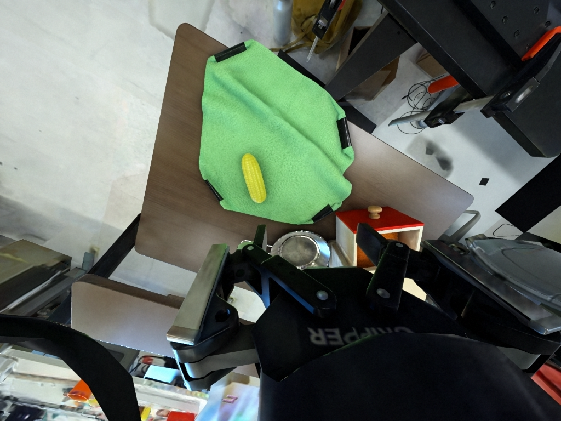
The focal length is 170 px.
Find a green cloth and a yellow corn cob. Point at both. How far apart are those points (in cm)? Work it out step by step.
Green cloth: pixel (316, 158), depth: about 30.7 cm
Yellow corn cob: pixel (250, 161), depth: about 28.8 cm
Difference across the image: about 11.8 cm
Depth difference = 30.7 - 28.8 = 1.9 cm
Total distance = sqrt(difference across the image^2 + depth difference^2) = sqrt(11.8^2 + 1.9^2) = 12.0 cm
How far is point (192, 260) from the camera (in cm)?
40.2
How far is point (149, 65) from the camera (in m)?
0.817
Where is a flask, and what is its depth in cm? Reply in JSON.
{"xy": [281, 28], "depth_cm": 67.3}
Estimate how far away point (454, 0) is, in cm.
20.7
